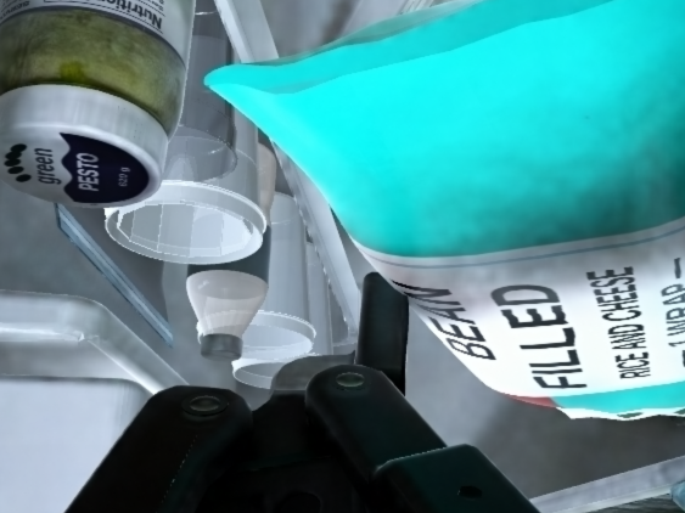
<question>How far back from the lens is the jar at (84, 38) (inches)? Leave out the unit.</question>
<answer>14.4</answer>
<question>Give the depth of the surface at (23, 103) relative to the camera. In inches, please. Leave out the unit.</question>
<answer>14.2</answer>
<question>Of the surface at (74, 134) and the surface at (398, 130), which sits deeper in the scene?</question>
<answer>surface at (74, 134)</answer>
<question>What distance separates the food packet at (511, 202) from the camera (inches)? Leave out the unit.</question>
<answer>4.0</answer>
